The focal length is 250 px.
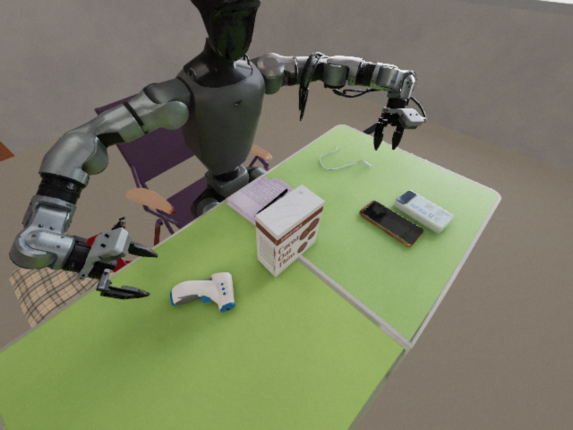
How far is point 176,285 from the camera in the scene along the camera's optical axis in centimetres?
59.0

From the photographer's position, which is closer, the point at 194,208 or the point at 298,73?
the point at 298,73

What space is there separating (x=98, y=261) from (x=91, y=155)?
0.631 ft

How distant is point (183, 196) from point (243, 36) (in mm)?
911

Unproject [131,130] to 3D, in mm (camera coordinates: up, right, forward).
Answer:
(166, -304, 497)

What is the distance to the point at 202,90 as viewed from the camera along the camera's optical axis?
0.545m

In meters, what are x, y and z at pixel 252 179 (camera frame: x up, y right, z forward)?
(0.133, -0.129, 0.953)

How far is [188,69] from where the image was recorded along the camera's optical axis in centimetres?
55.2

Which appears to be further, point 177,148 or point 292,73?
point 177,148

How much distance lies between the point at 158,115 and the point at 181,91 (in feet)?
0.224

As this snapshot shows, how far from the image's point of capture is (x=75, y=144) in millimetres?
450

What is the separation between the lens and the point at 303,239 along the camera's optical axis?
0.604m

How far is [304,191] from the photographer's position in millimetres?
570

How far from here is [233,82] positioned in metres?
0.577

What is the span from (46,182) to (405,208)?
809mm

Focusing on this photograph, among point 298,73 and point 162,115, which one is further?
point 298,73

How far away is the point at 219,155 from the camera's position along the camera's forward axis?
69.9 cm

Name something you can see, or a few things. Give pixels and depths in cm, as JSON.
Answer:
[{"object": "black phone", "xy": [405, 230], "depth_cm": 69.4}, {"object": "written paper sheets", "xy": [243, 199], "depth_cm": 79.0}, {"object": "white power bank", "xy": [431, 215], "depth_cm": 70.6}, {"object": "white box", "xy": [296, 213], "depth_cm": 52.9}]
